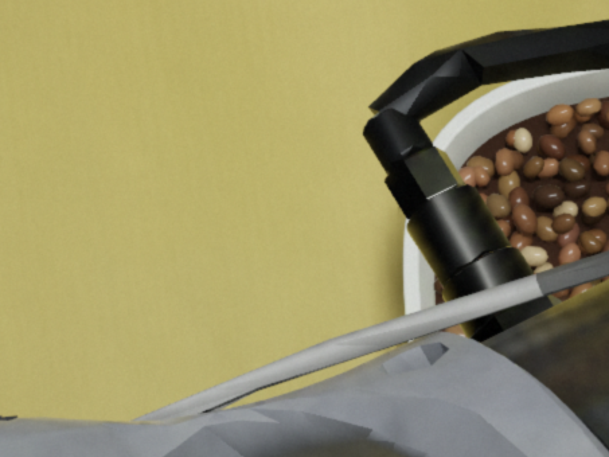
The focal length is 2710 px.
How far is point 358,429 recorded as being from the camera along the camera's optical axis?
277mm

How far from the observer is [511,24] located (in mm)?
601

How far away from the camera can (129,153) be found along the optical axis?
1.977ft

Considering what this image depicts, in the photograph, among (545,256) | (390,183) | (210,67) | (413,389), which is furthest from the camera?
(210,67)

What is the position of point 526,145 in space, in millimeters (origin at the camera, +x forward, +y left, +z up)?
(575, -47, 18)

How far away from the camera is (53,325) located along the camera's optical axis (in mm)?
593

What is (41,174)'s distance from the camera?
604mm

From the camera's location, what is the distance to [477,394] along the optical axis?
0.882 feet

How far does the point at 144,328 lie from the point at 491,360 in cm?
32.1

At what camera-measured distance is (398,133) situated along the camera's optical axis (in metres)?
0.314

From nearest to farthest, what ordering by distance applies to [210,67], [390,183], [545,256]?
[390,183]
[545,256]
[210,67]

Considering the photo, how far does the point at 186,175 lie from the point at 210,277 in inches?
0.96

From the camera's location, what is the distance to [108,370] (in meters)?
0.588

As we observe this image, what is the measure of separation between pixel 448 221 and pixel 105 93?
0.307 meters

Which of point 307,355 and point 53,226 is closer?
point 307,355

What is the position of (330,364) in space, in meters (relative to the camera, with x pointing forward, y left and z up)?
(0.287, -0.003, -0.014)

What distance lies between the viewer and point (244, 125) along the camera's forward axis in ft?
1.973

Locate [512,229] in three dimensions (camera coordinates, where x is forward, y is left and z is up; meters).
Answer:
(0.574, -0.044, 0.000)

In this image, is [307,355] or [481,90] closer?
[307,355]

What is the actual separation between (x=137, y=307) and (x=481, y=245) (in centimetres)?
29.0

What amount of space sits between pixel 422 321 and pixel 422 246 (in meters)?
0.025

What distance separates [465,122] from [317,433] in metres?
0.297

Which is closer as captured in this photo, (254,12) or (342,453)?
(342,453)
